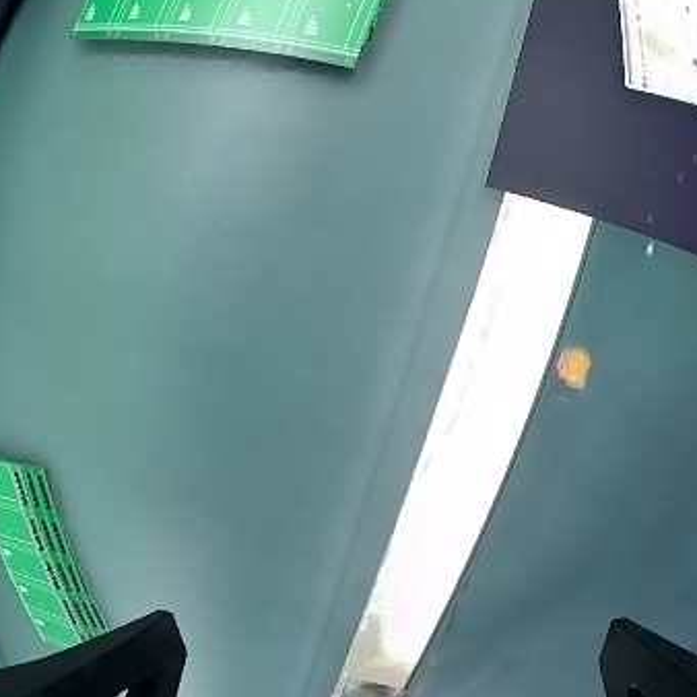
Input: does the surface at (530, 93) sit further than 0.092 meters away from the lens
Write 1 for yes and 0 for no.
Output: 1
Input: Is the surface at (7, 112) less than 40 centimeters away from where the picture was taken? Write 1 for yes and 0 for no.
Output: 1
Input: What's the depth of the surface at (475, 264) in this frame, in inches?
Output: roughly 8.6 inches
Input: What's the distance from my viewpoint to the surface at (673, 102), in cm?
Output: roughly 17.7 centimeters
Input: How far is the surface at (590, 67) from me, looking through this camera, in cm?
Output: roughly 18.2 centimeters
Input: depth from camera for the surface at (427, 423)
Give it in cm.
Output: roughly 23.6 centimeters
